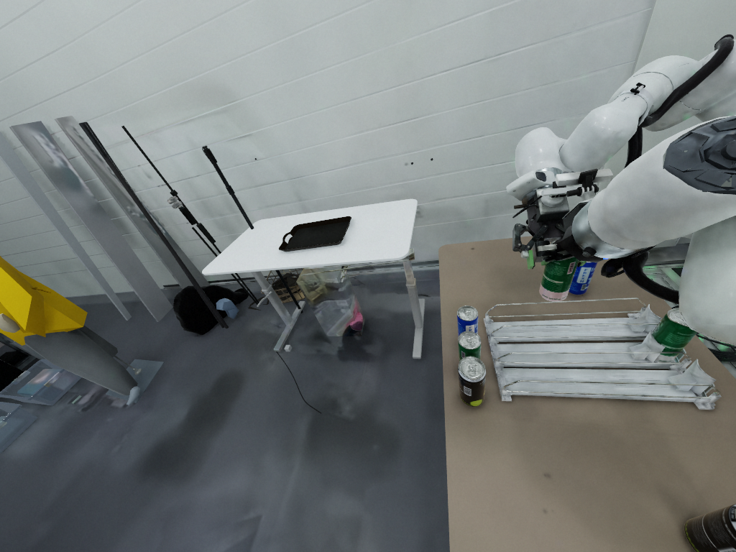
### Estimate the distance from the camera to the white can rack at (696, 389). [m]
It's about 0.53 m away.

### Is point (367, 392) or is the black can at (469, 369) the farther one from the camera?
Point (367, 392) is further away.

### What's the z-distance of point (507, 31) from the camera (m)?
It's 1.38 m away.

